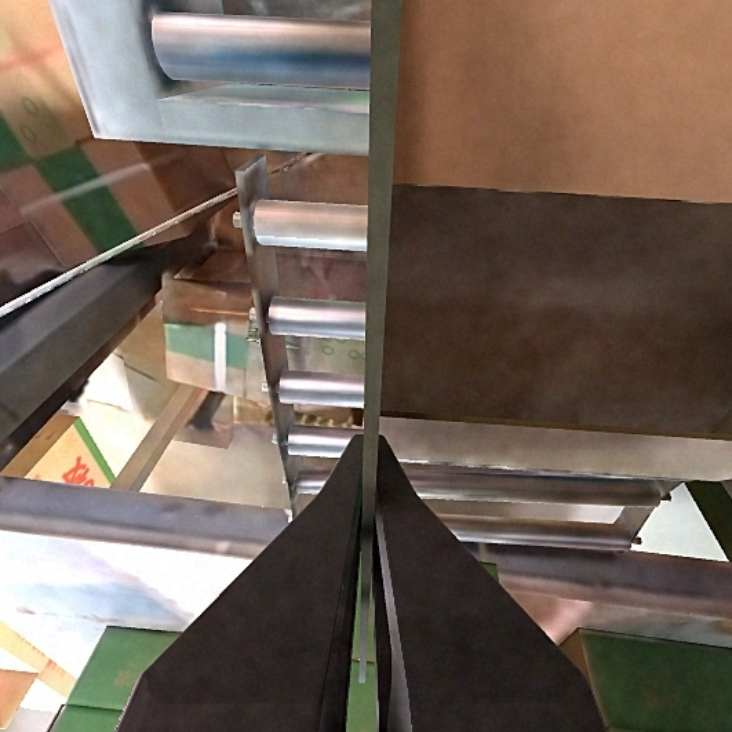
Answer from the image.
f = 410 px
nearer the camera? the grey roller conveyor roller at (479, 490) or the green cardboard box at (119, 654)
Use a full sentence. Comparing the grey roller conveyor roller at (479, 490) and the green cardboard box at (119, 654), the smaller distance from the camera belongs to the grey roller conveyor roller.
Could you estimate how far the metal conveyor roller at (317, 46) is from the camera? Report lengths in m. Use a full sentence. The distance from the camera to the metal conveyor roller at (317, 46) is 0.176 m.
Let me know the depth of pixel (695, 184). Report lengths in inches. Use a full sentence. The depth of pixel (695, 184) is 3.1 in.
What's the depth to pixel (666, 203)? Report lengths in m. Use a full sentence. Looking through the camera, pixel (666, 203) is about 0.135 m away.
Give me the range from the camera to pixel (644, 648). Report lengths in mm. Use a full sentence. Pixel (644, 648) has a depth from the camera of 480 mm.
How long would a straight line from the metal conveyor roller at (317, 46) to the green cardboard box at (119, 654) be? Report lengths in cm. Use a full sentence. Measured in 3D, the distance from the metal conveyor roller at (317, 46) to the green cardboard box at (119, 654) is 79.5 cm.
